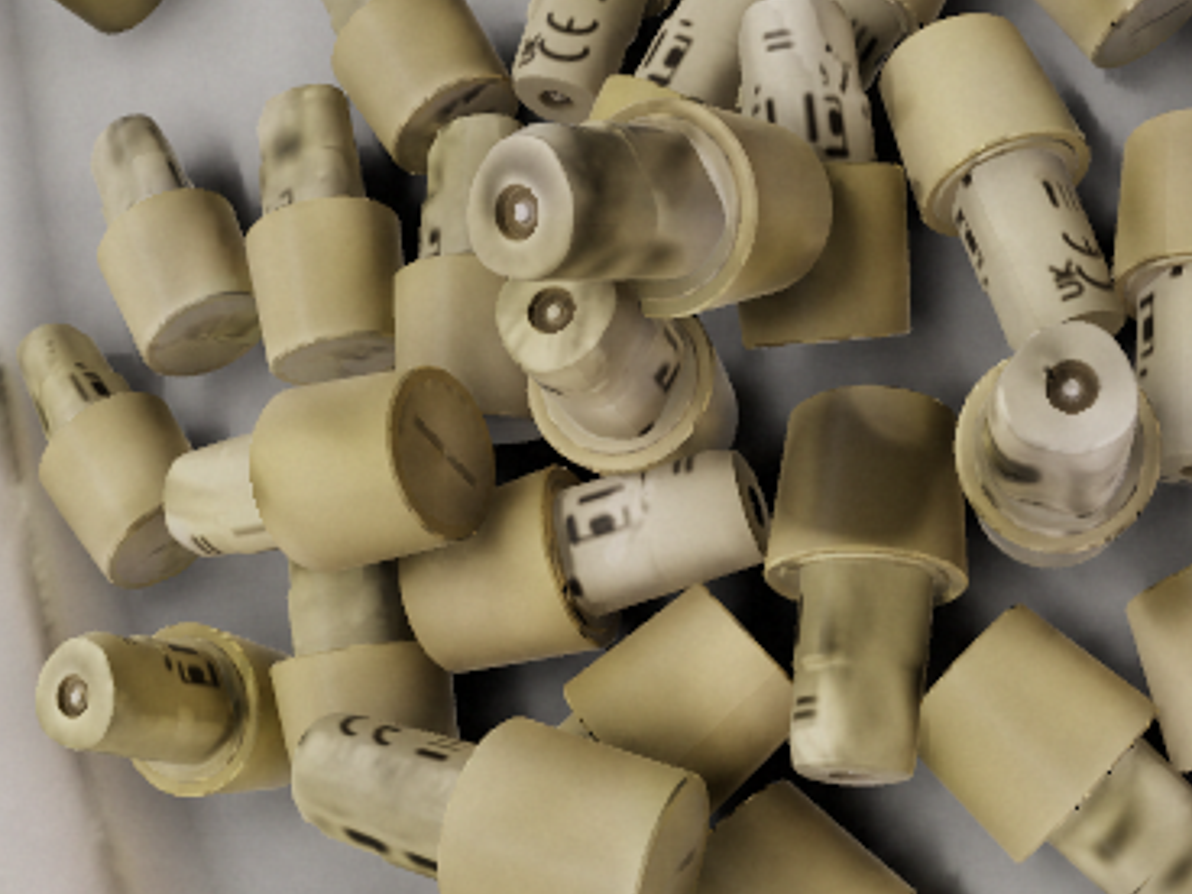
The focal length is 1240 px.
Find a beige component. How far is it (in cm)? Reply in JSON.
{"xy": [853, 542], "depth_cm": 11.7}
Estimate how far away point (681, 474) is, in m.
0.130
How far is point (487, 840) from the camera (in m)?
0.102
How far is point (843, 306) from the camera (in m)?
0.130
